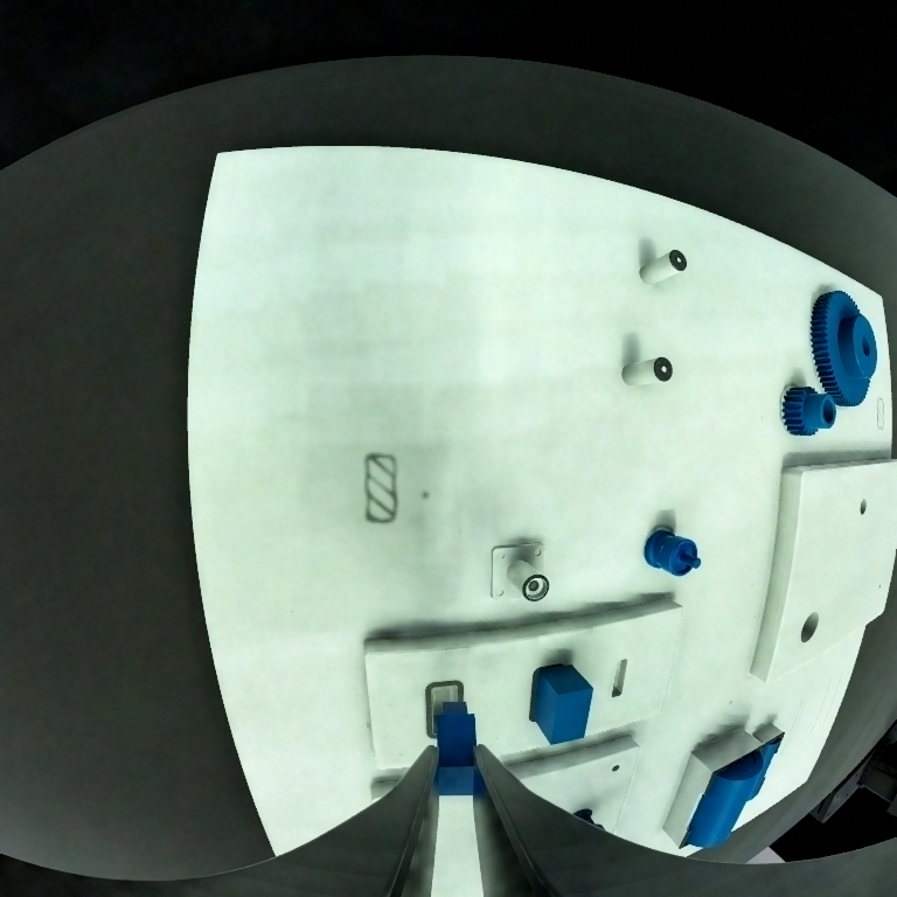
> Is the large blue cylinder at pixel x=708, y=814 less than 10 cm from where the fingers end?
Nope
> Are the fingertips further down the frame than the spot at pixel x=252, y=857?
Nope
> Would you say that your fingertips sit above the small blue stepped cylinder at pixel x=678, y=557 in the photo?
Nope
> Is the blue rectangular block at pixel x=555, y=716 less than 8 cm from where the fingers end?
Yep
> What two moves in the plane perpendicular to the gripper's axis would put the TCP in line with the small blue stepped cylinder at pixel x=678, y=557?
Right: 7.7 cm, up: 2.4 cm
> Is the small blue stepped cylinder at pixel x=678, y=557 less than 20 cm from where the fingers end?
Yep
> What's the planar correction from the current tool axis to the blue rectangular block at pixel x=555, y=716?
Right: 3.2 cm, down: 1.3 cm
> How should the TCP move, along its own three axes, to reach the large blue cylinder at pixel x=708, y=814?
Right: 13.1 cm, down: 11.9 cm, forward: 1.3 cm
